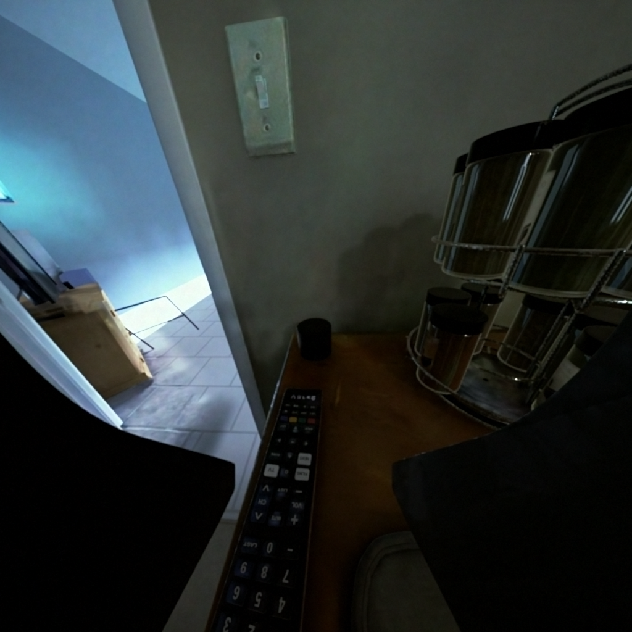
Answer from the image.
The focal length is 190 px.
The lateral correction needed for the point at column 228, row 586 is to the left.
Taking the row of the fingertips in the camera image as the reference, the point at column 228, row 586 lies below it.
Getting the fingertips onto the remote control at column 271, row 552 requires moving 25 mm to the left, 66 mm down and 25 mm forward.
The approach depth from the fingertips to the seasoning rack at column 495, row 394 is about 124 mm.
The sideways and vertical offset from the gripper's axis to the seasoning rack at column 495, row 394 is 199 mm to the right and 16 mm down.
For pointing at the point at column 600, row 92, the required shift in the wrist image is up.
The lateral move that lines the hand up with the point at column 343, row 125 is 36 mm to the right.
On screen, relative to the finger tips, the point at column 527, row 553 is lower.
